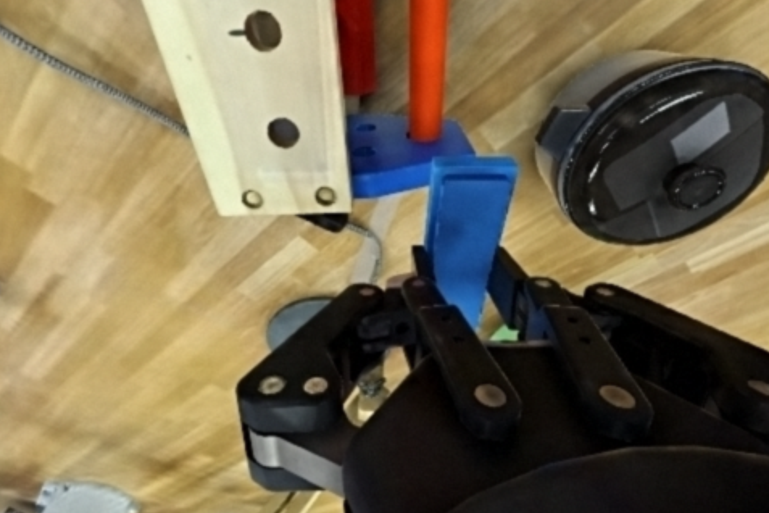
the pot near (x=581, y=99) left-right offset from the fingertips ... Right by 9cm.
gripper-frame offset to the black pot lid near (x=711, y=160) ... Right by 16cm, up by 4cm, forward by 6cm.
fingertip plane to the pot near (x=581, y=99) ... 9cm.
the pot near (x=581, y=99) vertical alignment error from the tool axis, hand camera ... Up by 8cm.
